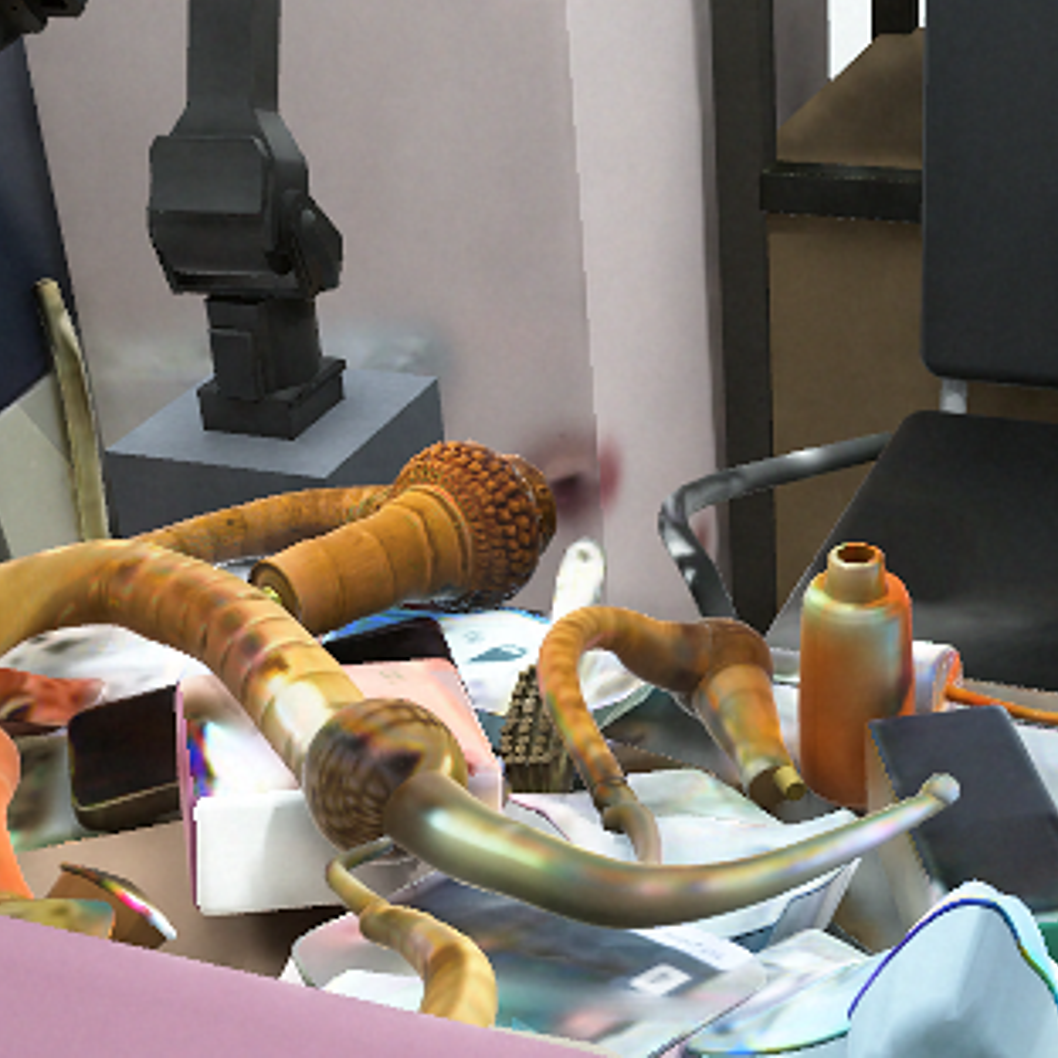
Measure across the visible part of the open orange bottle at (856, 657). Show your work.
True size ≈ 10.3 cm
Endpoints: (856, 542), (856, 806)
Size in pixels = 806 − 542 = 264 px
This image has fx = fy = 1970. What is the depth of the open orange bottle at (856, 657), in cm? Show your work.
Depth = focal length × true size ÷ size in pixels = 1970 × 10.3 ÷ 264 = 76.9 cm
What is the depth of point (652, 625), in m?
0.801
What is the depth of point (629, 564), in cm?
167.9
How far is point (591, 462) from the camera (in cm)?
159.3
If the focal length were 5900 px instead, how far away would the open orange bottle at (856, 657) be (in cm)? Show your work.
Depth = focal length × true size ÷ size in pixels = 5900 × 10.3 ÷ 264 = 230.2 cm
